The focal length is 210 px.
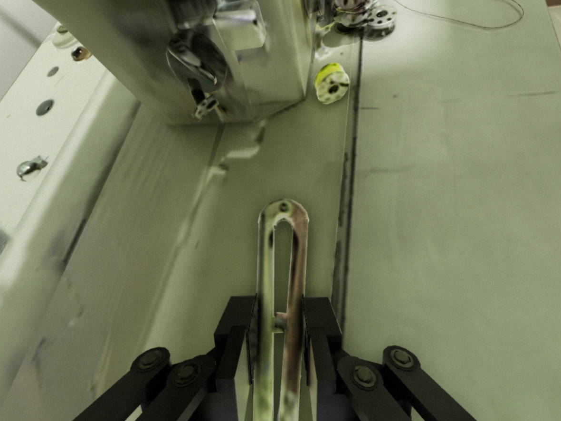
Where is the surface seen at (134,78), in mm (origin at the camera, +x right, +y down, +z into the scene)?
(-87, -79, 134)

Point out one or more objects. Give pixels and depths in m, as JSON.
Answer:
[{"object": "bobbin", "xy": [329, 78], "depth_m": 0.127}]

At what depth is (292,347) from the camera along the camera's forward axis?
68 millimetres

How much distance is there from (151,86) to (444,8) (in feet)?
0.664

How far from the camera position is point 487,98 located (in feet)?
0.385

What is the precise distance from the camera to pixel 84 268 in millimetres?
143

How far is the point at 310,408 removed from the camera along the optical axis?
8.6cm

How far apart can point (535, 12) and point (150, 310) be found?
287mm

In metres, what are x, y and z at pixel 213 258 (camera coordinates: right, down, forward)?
(-0.038, 0.028, 0.122)

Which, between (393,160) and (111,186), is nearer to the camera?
(393,160)

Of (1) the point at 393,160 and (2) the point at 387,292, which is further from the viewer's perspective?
(1) the point at 393,160

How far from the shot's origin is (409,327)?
0.291ft

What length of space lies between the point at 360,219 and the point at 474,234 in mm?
50

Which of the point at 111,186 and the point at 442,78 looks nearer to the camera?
the point at 442,78

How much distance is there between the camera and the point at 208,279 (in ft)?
0.389

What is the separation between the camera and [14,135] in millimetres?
230

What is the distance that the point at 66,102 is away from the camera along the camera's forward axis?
0.228 m

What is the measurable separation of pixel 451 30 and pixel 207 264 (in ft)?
0.700
